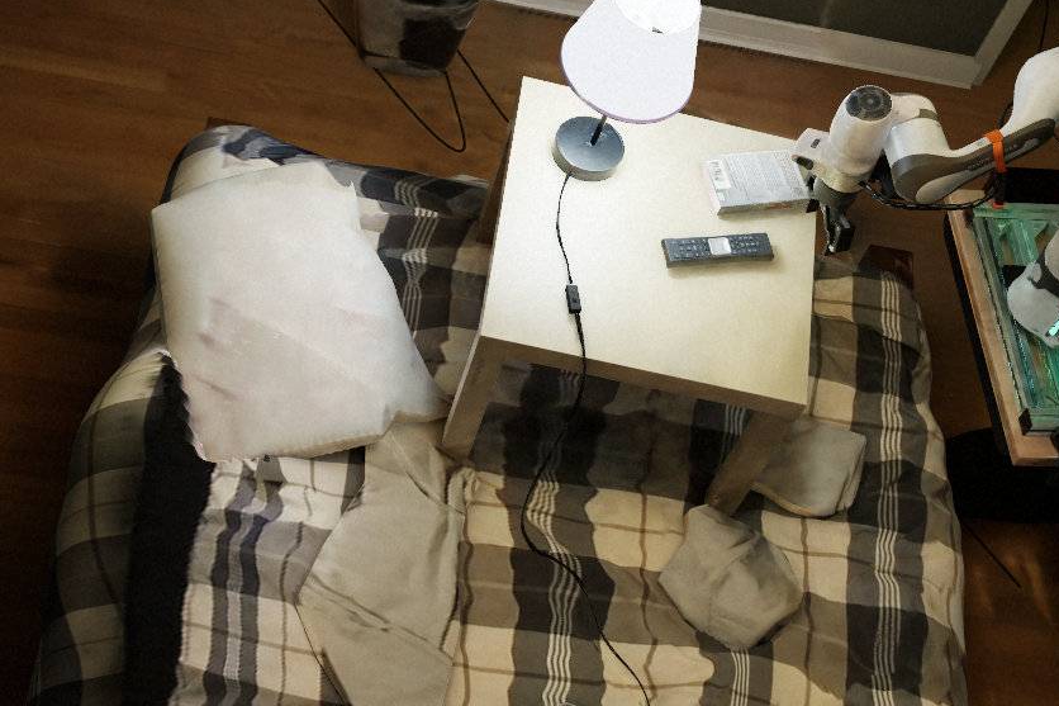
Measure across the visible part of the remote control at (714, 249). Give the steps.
Actual span ≈ 19.1 cm
Edges: (663, 253), (771, 246)
Span in the image = √((771 − 663)² + (253 − 246)²) = 108 px
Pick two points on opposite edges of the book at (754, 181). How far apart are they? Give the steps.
Actual span ≈ 17.5 cm
Edges: (705, 186), (801, 177)
Span in the image = √((801 − 705)² + (186 − 177)²) = 96 px
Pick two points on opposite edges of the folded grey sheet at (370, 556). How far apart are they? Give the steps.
Actual span ≈ 23.3 cm
Edges: (320, 550), (457, 569)
Span in the image = √((457 − 320)² + (569 − 550)²) = 138 px
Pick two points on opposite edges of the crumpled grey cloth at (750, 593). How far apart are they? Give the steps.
Actual span ≈ 23.4 cm
Edges: (676, 552), (792, 617)
Span in the image = √((792 − 676)² + (617 − 552)²) = 133 px
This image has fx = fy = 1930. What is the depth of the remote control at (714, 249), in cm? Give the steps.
Depth = focal length × actual span ÷ span in the image = 1930 × 19.1 ÷ 108 = 341.3 cm
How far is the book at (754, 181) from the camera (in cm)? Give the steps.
Depth = focal length × actual span ÷ span in the image = 1930 × 17.5 ÷ 96 = 351.8 cm
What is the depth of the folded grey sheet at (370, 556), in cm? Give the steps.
Depth = focal length × actual span ÷ span in the image = 1930 × 23.3 ÷ 138 = 325.9 cm
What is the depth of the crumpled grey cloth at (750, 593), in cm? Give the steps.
Depth = focal length × actual span ÷ span in the image = 1930 × 23.4 ÷ 133 = 339.6 cm
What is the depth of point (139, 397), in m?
3.255
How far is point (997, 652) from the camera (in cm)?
425.0
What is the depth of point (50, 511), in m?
3.876
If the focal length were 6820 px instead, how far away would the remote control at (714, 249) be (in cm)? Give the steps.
Depth = focal length × actual span ÷ span in the image = 6820 × 19.1 ÷ 108 = 1206.1 cm
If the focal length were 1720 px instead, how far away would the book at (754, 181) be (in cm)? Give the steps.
Depth = focal length × actual span ÷ span in the image = 1720 × 17.5 ÷ 96 = 313.5 cm
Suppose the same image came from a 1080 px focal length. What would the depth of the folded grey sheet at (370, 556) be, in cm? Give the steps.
Depth = focal length × actual span ÷ span in the image = 1080 × 23.3 ÷ 138 = 182.3 cm
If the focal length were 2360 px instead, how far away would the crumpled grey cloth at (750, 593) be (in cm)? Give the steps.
Depth = focal length × actual span ÷ span in the image = 2360 × 23.4 ÷ 133 = 415.2 cm
